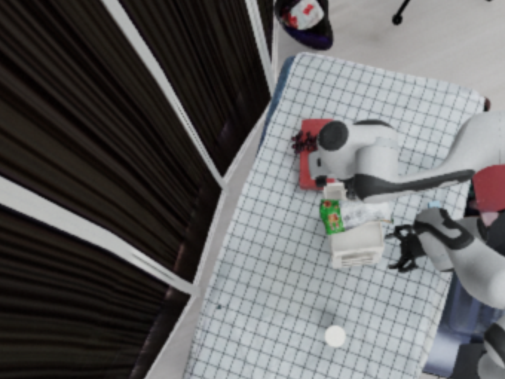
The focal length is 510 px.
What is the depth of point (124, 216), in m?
1.43
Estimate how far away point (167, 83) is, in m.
1.49
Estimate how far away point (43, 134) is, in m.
1.01
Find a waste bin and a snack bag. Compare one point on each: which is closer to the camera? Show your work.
Waste bin: pixel (294, 14), depth ≈ 233.8 cm
Snack bag: pixel (333, 220), depth ≈ 145.0 cm
Comparison: 145.0 < 233.8
Answer: snack bag
